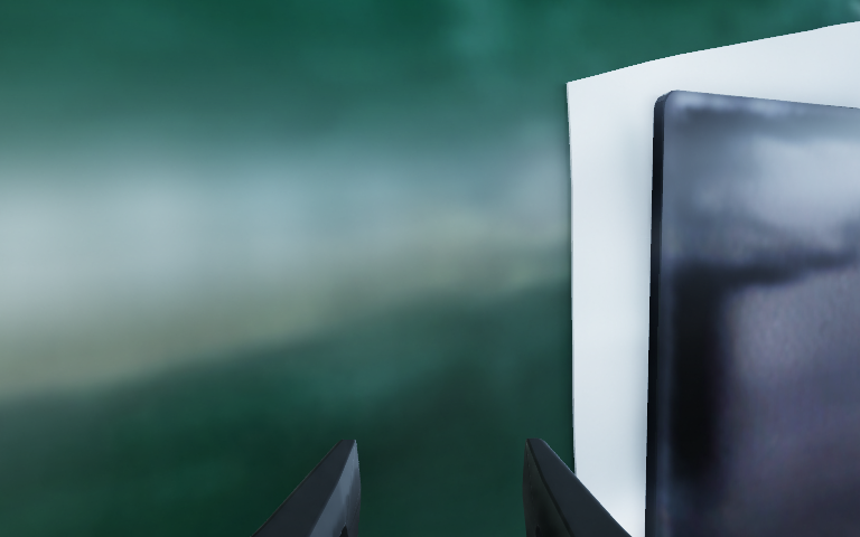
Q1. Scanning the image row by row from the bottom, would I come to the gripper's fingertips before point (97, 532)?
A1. No.

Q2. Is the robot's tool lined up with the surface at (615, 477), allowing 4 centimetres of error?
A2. no

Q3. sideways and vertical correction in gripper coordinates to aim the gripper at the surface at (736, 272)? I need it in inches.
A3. It's 4.5 inches right and 0.6 inches down.

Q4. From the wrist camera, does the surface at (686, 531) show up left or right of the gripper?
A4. Going by the photo, right.

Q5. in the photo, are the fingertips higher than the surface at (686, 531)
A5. Yes.

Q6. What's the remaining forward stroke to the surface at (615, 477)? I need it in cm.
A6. Around 7.2 centimetres forward.

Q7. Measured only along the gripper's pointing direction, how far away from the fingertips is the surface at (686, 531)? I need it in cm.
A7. Approximately 6.8 centimetres.

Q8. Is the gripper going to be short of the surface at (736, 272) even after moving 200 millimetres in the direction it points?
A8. no

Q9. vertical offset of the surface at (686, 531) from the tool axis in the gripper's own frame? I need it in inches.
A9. You'd move 3.9 inches down.

